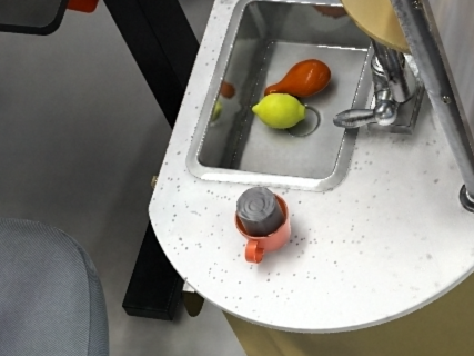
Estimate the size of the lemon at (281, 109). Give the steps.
Real size ≈ 4.5 cm
Endpoints: (265, 124), (295, 97)
Size in pixels = √((295 - 265)² + (124 - 97)²) = 40 px
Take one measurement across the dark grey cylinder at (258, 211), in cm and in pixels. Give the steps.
Real size ≈ 4.3 cm
Endpoints: (240, 221), (277, 202)
Size in pixels = √((277 - 240)² + (221 - 202)²) = 42 px
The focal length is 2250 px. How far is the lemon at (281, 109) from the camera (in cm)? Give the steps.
Distance = focal length · real size / size in pixels = 2250 · 4.5 / 40 = 253.1 cm
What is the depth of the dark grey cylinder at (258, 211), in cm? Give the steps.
Distance = focal length · real size / size in pixels = 2250 · 4.3 / 42 = 230.4 cm
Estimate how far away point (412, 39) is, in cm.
212.3
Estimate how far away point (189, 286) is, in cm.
254.2
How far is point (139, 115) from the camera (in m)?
3.246
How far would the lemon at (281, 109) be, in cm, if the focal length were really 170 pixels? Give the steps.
Distance = focal length · real size / size in pixels = 170 · 4.5 / 40 = 19.1 cm
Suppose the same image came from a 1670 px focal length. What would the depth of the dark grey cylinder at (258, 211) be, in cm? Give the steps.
Distance = focal length · real size / size in pixels = 1670 · 4.3 / 42 = 171.0 cm
